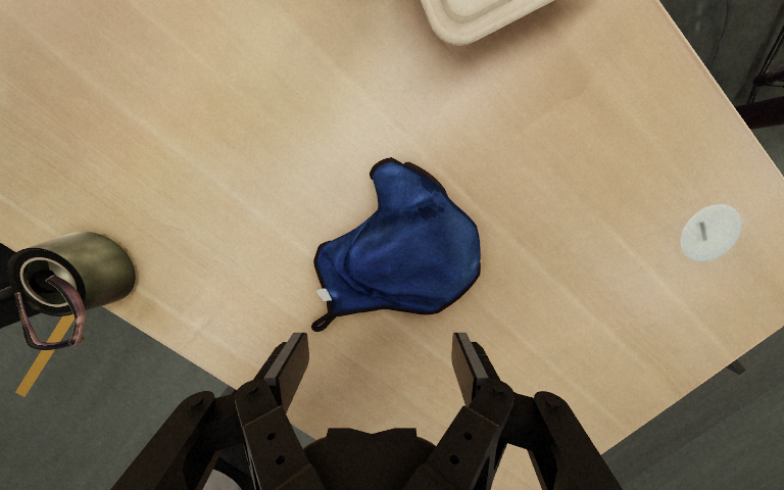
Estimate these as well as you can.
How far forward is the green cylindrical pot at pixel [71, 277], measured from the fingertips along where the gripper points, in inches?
4.8 inches

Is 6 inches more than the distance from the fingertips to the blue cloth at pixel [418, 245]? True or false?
True

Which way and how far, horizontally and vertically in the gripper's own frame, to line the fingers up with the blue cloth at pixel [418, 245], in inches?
Right: 1.2 inches, then up: 1.4 inches

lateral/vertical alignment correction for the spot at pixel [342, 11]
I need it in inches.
Left: 1.7 inches, then up: 10.3 inches

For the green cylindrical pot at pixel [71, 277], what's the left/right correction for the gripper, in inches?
Left: 13.5 inches

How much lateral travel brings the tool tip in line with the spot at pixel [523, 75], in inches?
Right: 5.8 inches

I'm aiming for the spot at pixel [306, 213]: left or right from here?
Left

